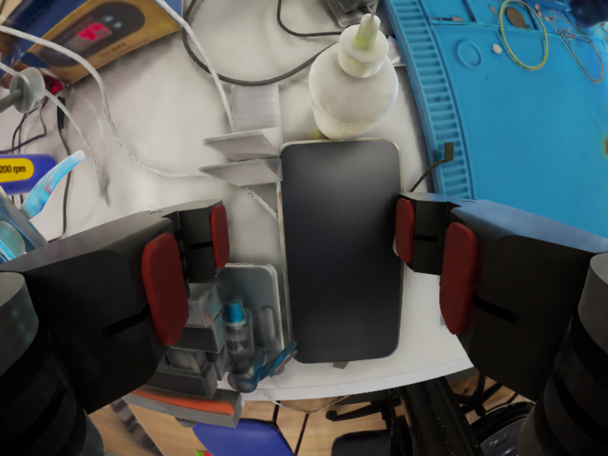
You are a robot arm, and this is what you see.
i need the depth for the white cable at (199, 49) ~5.1 inches
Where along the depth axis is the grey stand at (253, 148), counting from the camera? ~5.7 inches
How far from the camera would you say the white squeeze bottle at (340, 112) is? ~4.2 inches
